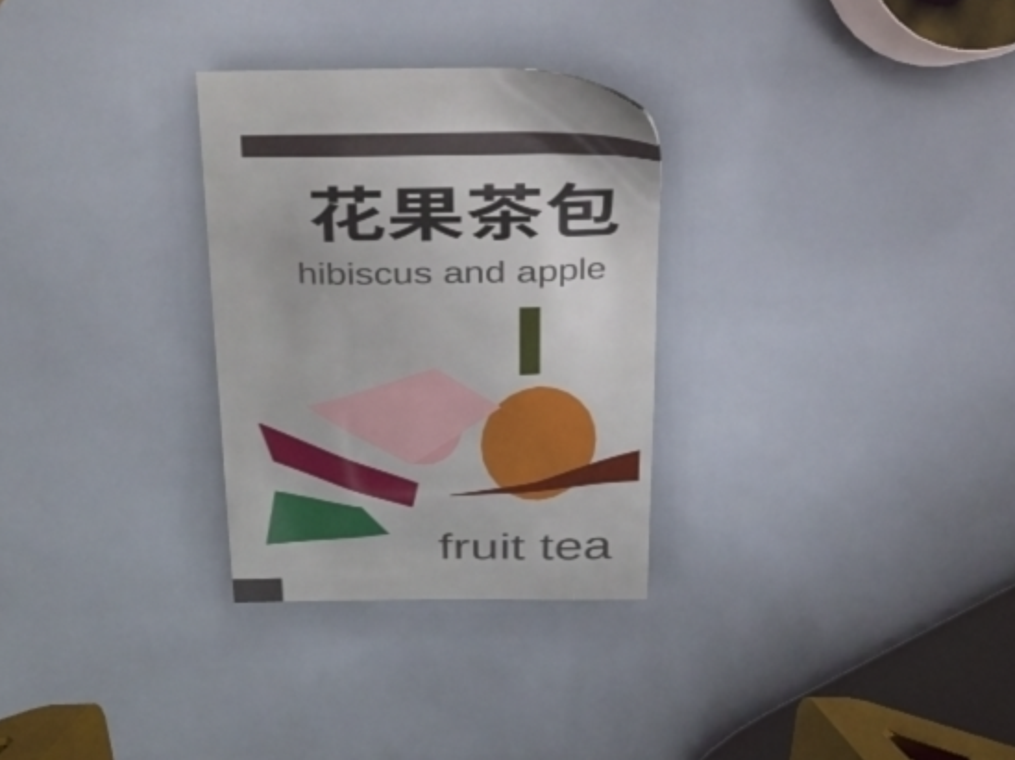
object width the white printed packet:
69 mm
